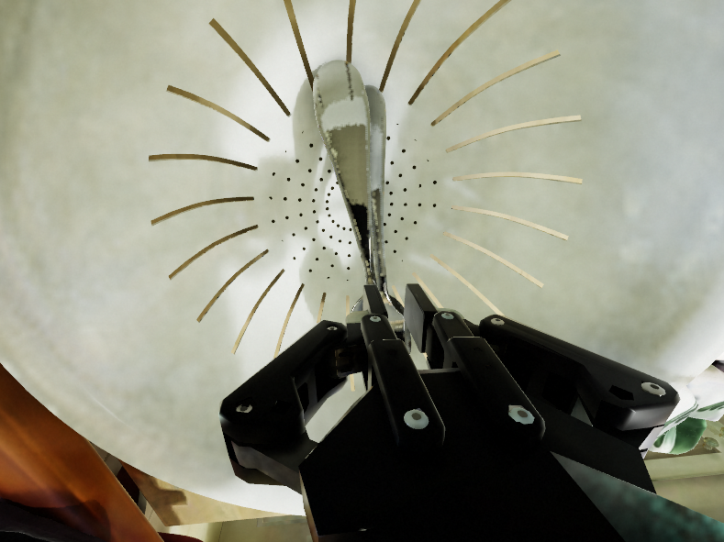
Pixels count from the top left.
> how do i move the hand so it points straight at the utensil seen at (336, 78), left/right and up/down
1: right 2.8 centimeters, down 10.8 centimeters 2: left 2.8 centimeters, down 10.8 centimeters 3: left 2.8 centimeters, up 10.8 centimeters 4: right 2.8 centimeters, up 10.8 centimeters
3: left 2.8 centimeters, up 10.8 centimeters
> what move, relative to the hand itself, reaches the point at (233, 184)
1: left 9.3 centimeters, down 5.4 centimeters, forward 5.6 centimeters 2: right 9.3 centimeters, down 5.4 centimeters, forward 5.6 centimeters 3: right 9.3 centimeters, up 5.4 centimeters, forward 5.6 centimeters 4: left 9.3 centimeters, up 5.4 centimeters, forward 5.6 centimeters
4: left 9.3 centimeters, up 5.4 centimeters, forward 5.6 centimeters
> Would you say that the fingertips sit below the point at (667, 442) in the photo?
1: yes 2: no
2: no
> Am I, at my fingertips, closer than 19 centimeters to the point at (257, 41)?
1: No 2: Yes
2: Yes
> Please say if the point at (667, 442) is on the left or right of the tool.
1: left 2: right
2: right
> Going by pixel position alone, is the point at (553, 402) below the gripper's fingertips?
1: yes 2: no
1: yes
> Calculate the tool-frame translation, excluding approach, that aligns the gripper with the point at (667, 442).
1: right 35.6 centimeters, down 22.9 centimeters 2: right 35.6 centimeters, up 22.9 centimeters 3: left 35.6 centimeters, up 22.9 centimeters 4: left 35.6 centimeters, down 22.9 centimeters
1: right 35.6 centimeters, down 22.9 centimeters
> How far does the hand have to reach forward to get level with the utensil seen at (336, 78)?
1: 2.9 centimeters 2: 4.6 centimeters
2: 4.6 centimeters
